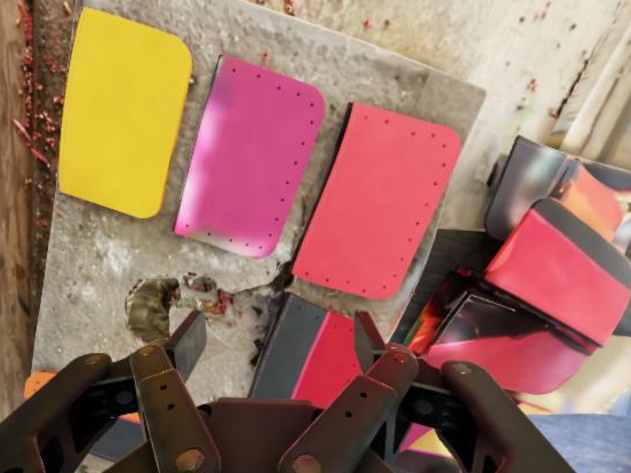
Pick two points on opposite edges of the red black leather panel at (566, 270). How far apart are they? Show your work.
True size: about 7.1 cm
Edge pixels: (539, 316), (592, 228)
Size in the image = sqrt((592 - 539)^2 + (316 - 228)^2) = 103 px
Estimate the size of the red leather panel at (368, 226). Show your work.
True size: about 11.3 cm
Edge pixels: (345, 291), (408, 116)
Size in the image = sqrt((408 - 345)^2 + (291 - 116)^2) = 186 px
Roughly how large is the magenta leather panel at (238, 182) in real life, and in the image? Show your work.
True size: about 11.4 cm
Edge pixels: (217, 247), (276, 71)
Size in the image = sqrt((276 - 217)^2 + (247 - 71)^2) = 186 px
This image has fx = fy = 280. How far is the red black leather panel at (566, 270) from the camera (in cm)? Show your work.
Distance from the camera = focal length * true size / size in the image = 280 * 7.1 / 103 = 19.3 cm
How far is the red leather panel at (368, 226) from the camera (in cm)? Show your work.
Distance from the camera = focal length * true size / size in the image = 280 * 11.3 / 186 = 17.0 cm
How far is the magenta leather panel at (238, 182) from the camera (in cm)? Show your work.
Distance from the camera = focal length * true size / size in the image = 280 * 11.4 / 186 = 17.2 cm
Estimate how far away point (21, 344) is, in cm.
26.6
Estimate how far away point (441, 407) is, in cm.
9.4
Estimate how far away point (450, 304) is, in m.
0.233
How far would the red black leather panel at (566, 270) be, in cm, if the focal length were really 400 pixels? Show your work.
Distance from the camera = focal length * true size / size in the image = 400 * 7.1 / 103 = 27.6 cm
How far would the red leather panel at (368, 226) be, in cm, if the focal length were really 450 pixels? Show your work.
Distance from the camera = focal length * true size / size in the image = 450 * 11.3 / 186 = 27.3 cm
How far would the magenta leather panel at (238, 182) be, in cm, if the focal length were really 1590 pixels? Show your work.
Distance from the camera = focal length * true size / size in the image = 1590 * 11.4 / 186 = 97.5 cm
